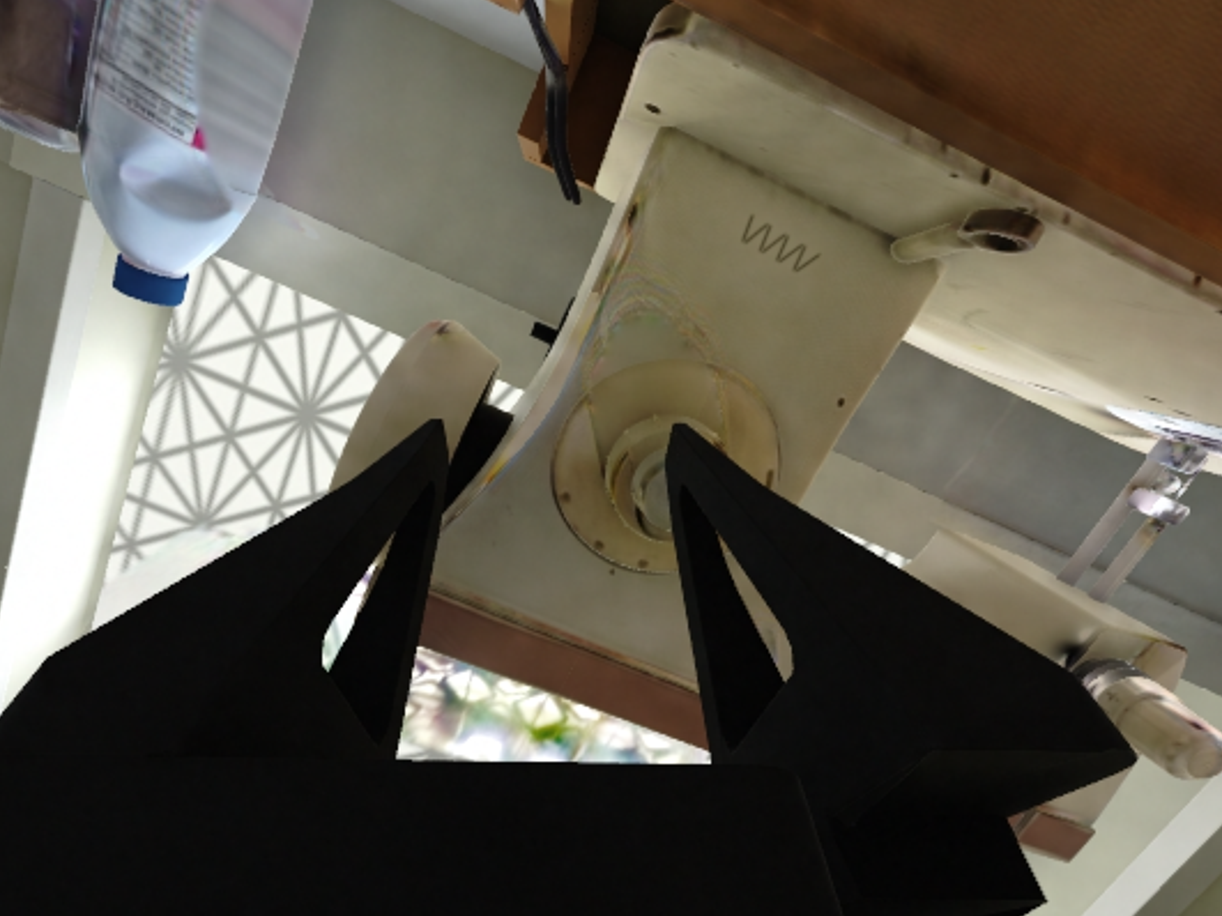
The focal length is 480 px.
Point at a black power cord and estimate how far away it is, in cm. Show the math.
Pixel: (558, 123)
Edge pixels: (537, 6), (574, 204)
Size in the image = √((574 − 537)² + (204 − 6)²) = 201 px
Actual size ≈ 7.8 cm
Depth = focal length × actual size ÷ size in the image = 480 × 7.8 ÷ 201 = 18.6 cm
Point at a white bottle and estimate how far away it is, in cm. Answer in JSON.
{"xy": [203, 26], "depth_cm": 23.5}
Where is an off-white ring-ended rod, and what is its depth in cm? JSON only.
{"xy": [993, 224], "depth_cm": 10.7}
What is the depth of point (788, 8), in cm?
8.4
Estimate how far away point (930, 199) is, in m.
0.12
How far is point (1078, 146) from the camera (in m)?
0.09
